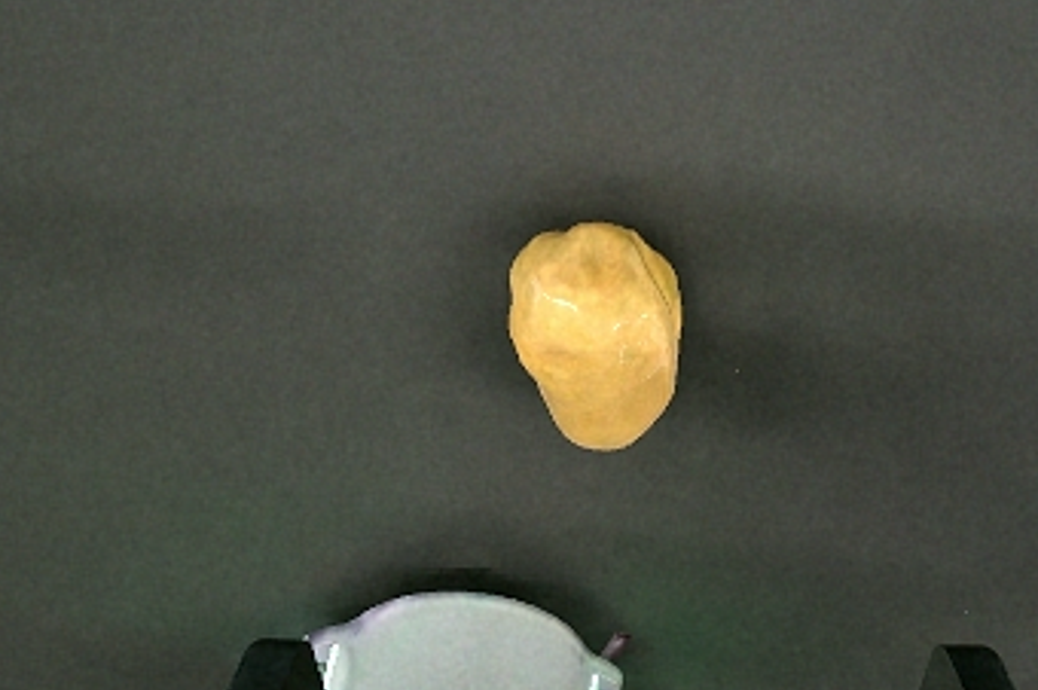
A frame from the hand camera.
(1) From this vantage point, how far off is the yellow potato?
1. 5 inches
2. 10 inches
3. 2 inches
4. 22 inches
Solution: 2
